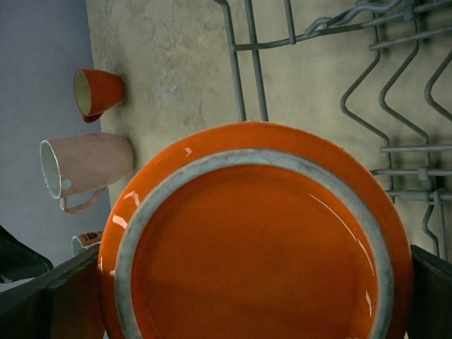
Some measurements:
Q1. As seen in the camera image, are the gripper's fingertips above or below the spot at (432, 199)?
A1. Below.

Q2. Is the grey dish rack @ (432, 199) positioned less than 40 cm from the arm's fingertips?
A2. Yes.

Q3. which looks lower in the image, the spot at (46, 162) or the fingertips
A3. The fingertips.

